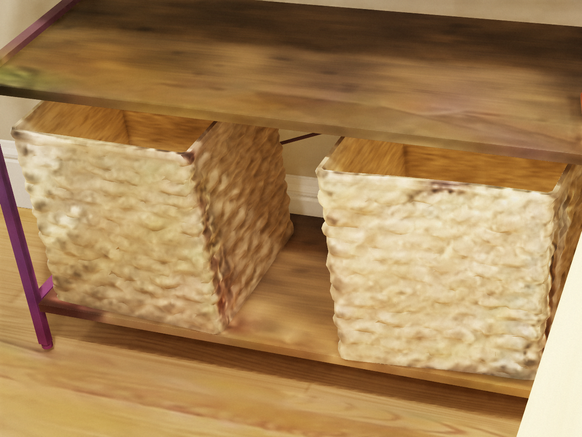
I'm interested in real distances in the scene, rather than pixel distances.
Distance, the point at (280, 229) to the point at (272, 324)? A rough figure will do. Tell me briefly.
Best guess: 0.2m.
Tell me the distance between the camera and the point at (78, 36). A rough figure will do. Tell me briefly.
The point at (78, 36) sits about 1.9m away.
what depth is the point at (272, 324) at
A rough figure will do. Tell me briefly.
Maybe 1.9m.
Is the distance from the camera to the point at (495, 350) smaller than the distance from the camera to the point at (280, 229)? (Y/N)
Y
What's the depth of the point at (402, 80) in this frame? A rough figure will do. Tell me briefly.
Depth: 1.7m.
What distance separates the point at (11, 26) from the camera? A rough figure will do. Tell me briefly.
2.2m from the camera.
